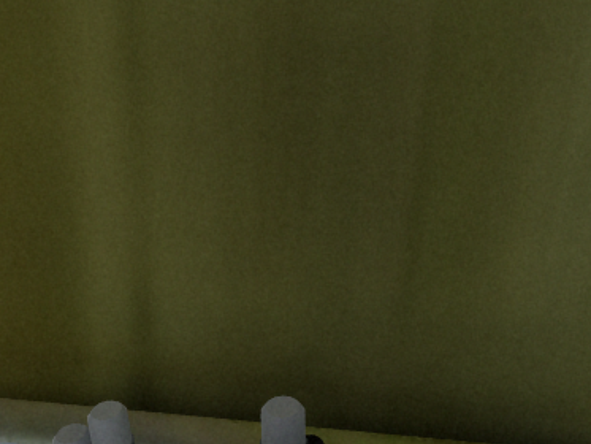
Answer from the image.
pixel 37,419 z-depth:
12 cm
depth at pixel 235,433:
13 cm
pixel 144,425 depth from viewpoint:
13 cm
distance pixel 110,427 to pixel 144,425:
2 cm
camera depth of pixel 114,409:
11 cm
